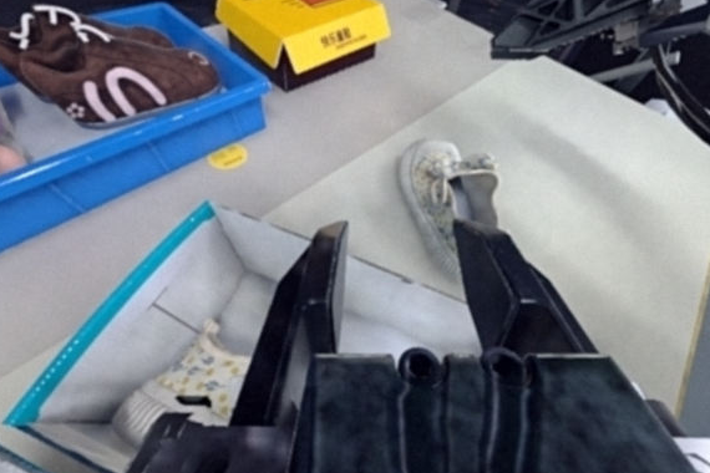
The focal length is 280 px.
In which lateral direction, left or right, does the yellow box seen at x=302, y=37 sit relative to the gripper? Left, no doubt.
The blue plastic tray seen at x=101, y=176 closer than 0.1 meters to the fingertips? No
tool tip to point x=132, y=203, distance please The fingertips are 0.316 meters from point x=132, y=203.
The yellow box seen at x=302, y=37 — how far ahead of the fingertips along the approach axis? 0.364 meters along the approach axis.
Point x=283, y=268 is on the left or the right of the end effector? Going by the photo, left.
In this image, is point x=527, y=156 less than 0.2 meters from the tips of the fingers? No
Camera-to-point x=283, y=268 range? Estimated at 0.227 meters.
